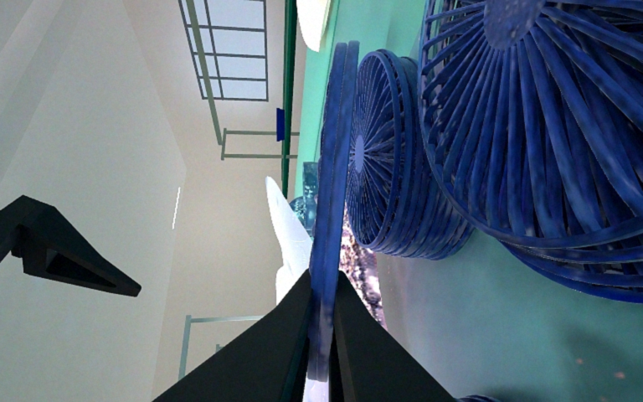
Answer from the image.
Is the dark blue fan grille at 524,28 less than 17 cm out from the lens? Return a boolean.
True
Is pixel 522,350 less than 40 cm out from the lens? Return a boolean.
True
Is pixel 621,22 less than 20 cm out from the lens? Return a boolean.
True
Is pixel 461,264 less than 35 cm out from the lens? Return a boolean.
True
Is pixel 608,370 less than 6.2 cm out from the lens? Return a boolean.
False
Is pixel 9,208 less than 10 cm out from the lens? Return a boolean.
False
